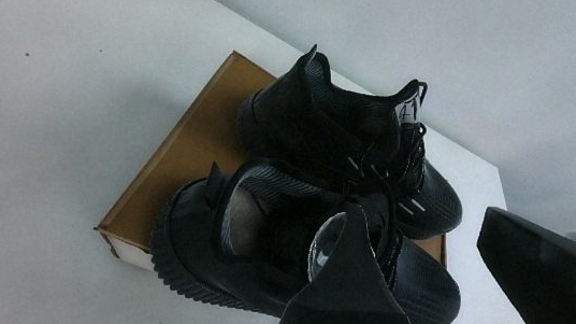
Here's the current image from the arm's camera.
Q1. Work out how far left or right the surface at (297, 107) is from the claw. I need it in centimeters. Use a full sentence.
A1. The off-center distance of the surface at (297, 107) from the gripper centerline is 6.0 cm left.

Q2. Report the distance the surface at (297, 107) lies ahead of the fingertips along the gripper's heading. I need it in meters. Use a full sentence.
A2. The along-axis distance from the fingertips to the surface at (297, 107) works out to 0.107 m.

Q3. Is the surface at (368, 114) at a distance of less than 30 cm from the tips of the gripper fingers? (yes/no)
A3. Yes

